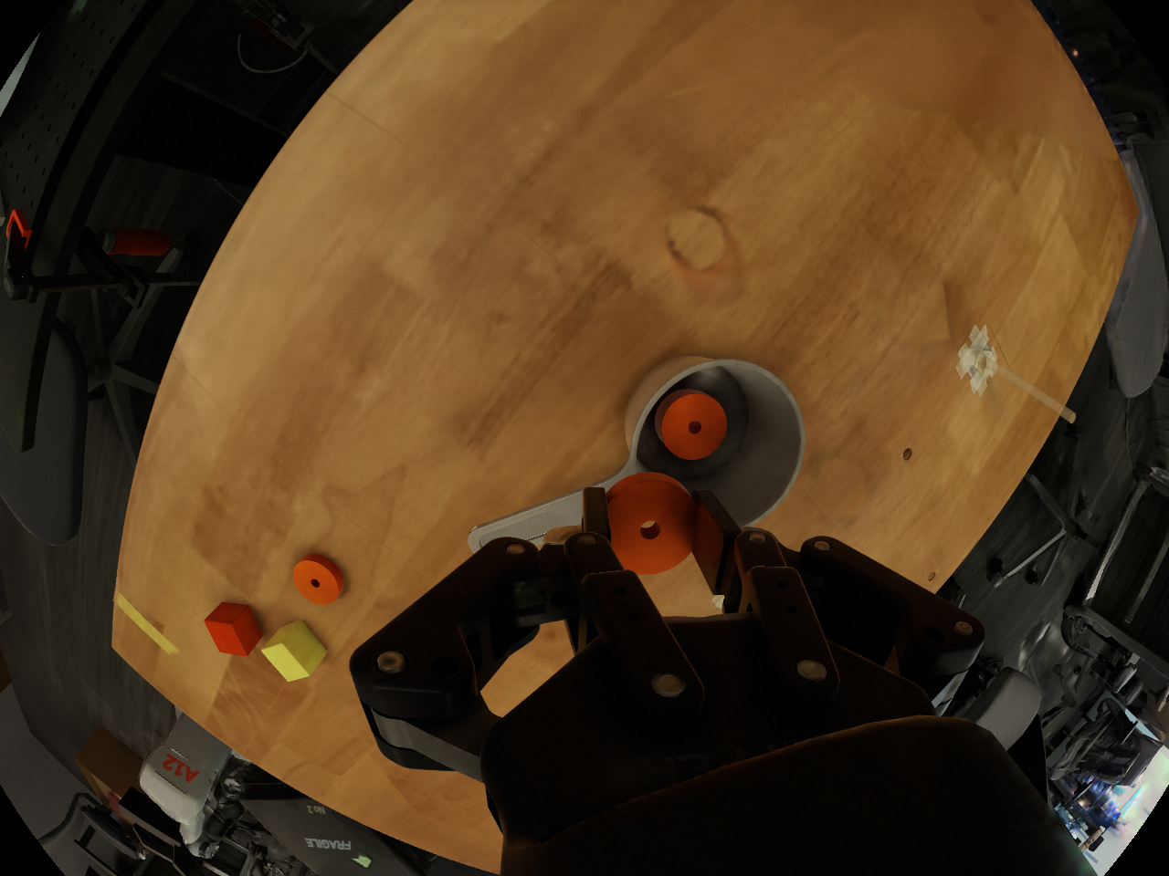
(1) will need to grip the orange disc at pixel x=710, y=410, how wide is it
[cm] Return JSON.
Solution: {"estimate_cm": 4}
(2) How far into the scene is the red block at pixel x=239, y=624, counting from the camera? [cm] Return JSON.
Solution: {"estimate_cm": 27}
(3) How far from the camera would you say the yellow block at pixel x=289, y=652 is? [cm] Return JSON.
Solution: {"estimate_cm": 27}
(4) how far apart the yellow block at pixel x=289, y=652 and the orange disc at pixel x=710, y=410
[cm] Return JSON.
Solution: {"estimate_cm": 33}
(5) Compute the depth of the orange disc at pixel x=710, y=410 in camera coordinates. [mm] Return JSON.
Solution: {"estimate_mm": 239}
